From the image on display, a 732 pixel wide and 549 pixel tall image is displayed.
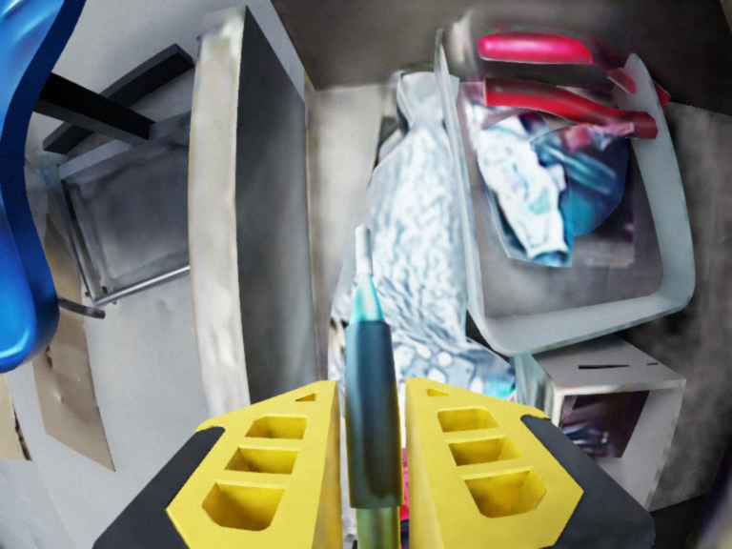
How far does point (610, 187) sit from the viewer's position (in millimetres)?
189

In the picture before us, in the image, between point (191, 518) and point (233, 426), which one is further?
point (233, 426)

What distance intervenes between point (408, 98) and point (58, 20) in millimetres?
256

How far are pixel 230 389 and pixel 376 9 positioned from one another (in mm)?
176

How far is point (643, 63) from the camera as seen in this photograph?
5.99 inches

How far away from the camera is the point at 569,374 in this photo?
14.8 cm

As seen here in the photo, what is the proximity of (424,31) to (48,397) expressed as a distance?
1111mm

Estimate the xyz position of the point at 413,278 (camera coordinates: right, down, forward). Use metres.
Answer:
(0.025, 0.002, 0.194)

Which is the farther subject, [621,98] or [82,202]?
[82,202]

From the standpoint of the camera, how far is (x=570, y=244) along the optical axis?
183mm

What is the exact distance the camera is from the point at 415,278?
193 mm

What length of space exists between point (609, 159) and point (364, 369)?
0.203 metres

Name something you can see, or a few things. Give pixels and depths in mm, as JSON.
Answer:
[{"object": "dark screwdriver", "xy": [381, 417], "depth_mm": 81}, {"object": "plastic tray", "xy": [527, 332], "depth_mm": 188}, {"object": "crumpled wrapper", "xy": [507, 178], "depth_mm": 194}, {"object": "blue chair", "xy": [45, 27], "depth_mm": 145}]

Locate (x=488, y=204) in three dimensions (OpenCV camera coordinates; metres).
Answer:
(0.075, -0.043, 0.215)

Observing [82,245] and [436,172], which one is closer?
[436,172]

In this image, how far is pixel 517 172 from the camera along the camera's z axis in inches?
7.58

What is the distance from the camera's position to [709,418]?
0.205 meters

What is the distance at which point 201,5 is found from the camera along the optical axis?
1.926ft
